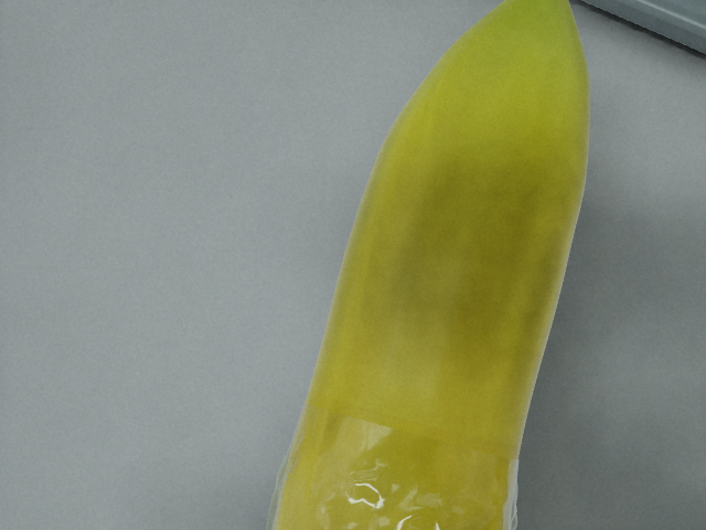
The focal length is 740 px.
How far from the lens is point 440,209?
3.86 inches

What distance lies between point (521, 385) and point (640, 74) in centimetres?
12.0

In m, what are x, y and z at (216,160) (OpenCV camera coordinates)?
(-0.039, -0.030, 0.213)

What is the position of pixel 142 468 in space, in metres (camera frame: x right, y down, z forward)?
(-0.058, 0.056, 0.204)

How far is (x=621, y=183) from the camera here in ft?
0.606

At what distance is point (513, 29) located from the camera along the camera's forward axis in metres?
0.105

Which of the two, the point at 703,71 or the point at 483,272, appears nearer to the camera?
the point at 483,272

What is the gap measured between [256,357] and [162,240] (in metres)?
0.045

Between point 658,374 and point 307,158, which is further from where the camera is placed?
point 307,158

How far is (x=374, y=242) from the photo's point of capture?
10.2 cm

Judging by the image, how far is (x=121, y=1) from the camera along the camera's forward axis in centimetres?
23.0

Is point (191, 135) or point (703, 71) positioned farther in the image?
point (191, 135)

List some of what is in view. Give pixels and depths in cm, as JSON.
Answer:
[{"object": "yellow banana", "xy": [478, 282], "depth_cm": 9.7}]

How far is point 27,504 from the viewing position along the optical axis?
21.1 cm

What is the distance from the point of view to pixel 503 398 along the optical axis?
9.9cm

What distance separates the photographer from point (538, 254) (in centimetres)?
9.9

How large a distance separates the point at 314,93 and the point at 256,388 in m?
0.084
